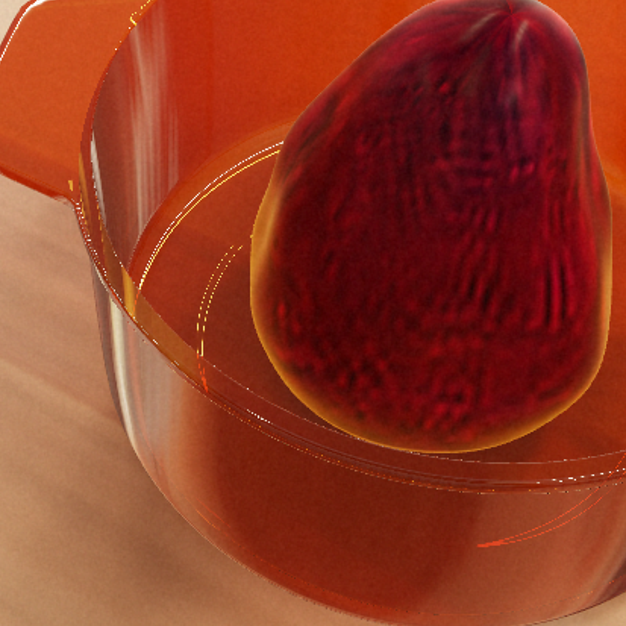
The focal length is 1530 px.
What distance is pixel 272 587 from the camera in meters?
0.172

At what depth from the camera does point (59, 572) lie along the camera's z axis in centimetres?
17.1

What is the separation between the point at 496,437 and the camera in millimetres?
177

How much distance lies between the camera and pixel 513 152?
5.99 inches

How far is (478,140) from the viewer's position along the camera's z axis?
15.1cm

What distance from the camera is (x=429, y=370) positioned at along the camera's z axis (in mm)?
168

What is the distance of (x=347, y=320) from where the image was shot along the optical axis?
166mm

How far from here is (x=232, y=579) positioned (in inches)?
6.79

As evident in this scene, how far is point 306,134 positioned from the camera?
0.168 m
